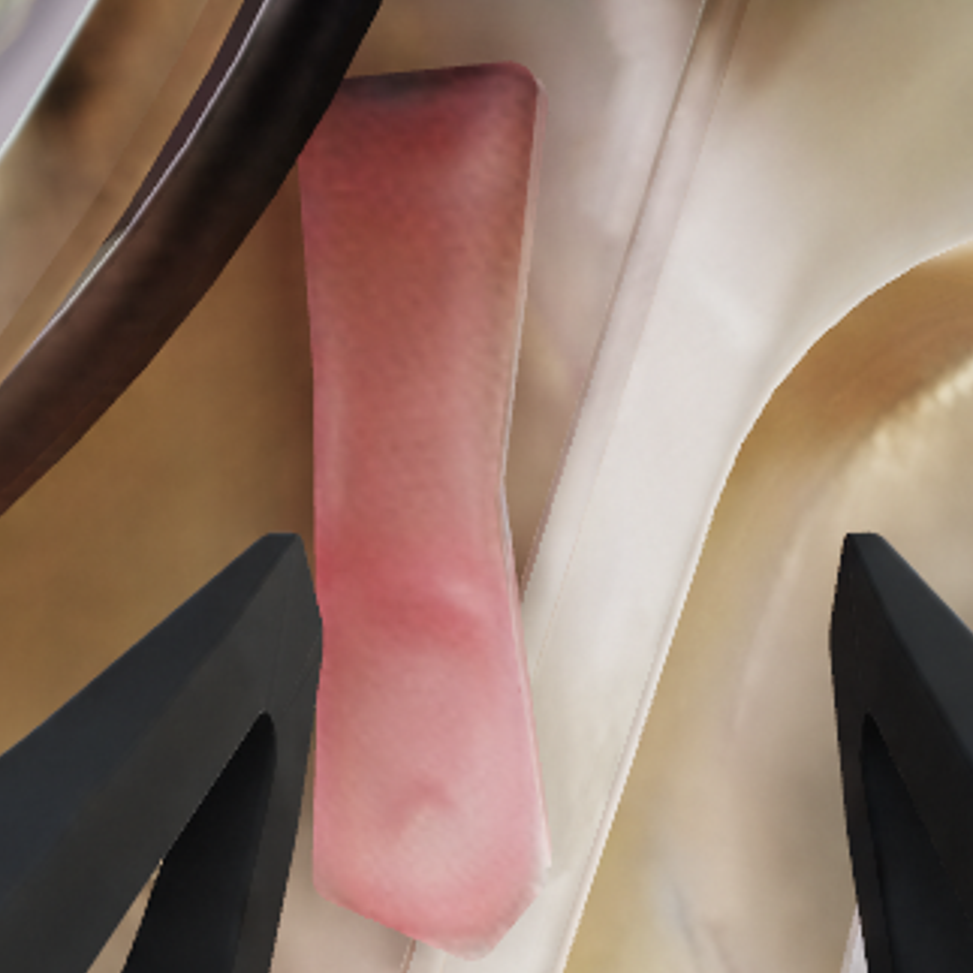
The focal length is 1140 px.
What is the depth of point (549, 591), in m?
0.18
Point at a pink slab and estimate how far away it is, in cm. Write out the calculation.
Location: (450, 866)
Opposite edges: (422, 69), (426, 942)
Span in the image = √((426 − 422)² + (942 − 69)²) = 873 px
Physical span ≈ 13.0 cm
Distance = focal length × physical span / span in the image = 1140 × 13.0 / 873 = 17.0 cm
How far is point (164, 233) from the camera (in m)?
0.10
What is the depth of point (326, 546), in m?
0.17
